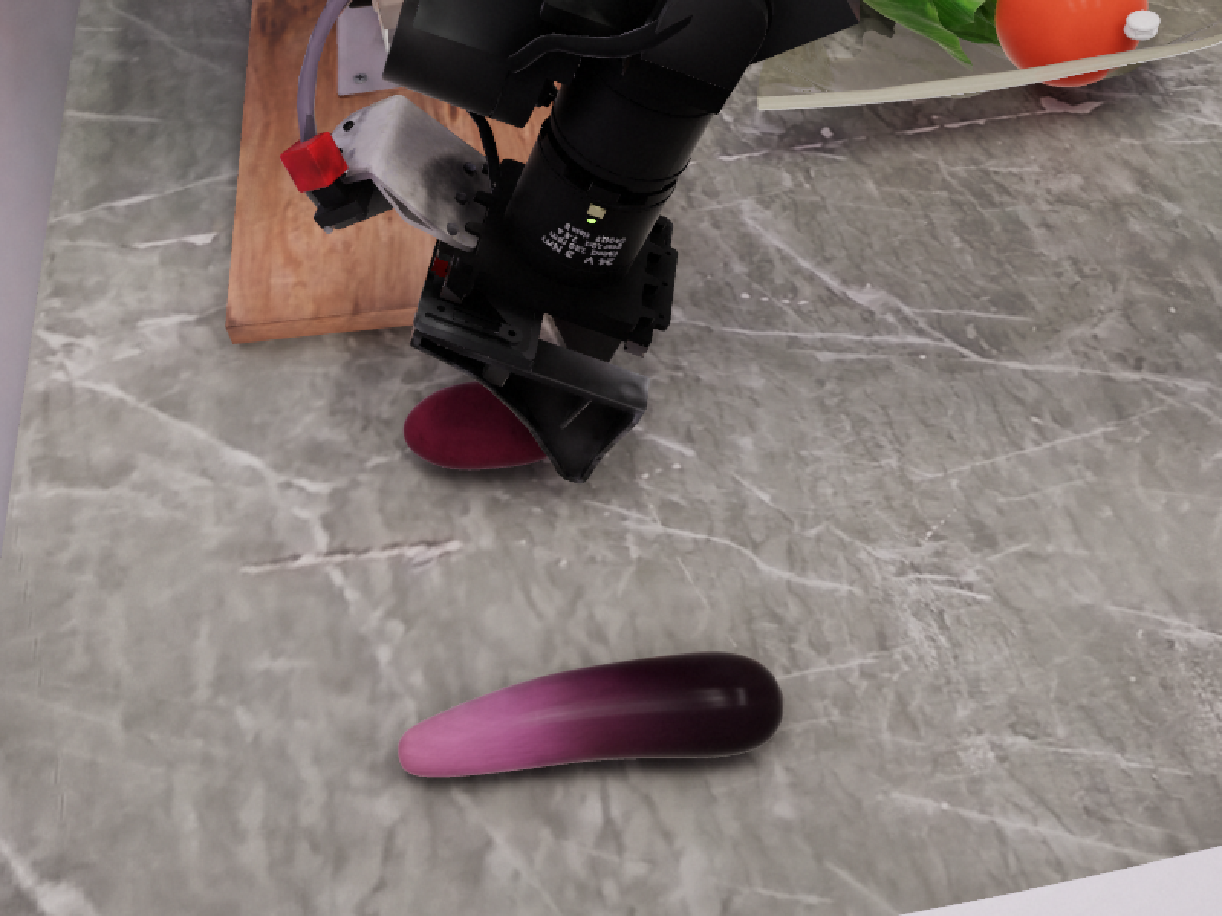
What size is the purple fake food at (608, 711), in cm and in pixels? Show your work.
True size ≈ 15.3 cm
Edges: (411, 726), (784, 698)
Size in pixels = √((784 − 411)² + (726 − 698)²) = 374 px
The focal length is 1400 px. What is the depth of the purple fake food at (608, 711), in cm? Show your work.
Distance = focal length × true size ÷ size in pixels = 1400 × 15.3 ÷ 374 = 57.3 cm
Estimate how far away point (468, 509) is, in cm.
66.6
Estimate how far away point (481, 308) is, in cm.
56.7
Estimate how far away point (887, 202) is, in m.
0.752
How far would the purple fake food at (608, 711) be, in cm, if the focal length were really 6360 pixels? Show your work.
Distance = focal length × true size ÷ size in pixels = 6360 × 15.3 ÷ 374 = 260.2 cm
